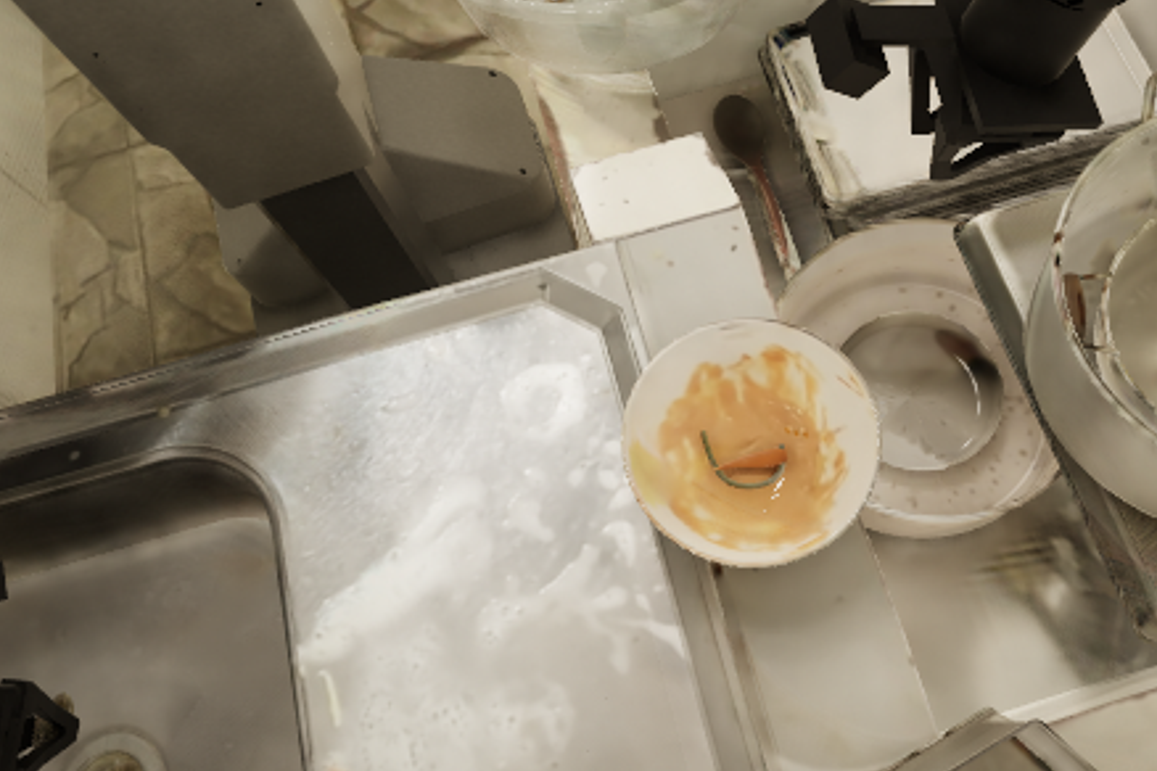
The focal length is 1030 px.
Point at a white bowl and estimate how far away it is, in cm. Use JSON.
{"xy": [767, 407], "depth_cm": 74.6}
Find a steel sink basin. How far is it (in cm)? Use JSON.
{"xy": [59, 518], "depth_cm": 83.6}
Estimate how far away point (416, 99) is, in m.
1.448
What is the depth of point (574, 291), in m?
0.805
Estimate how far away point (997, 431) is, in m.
1.177
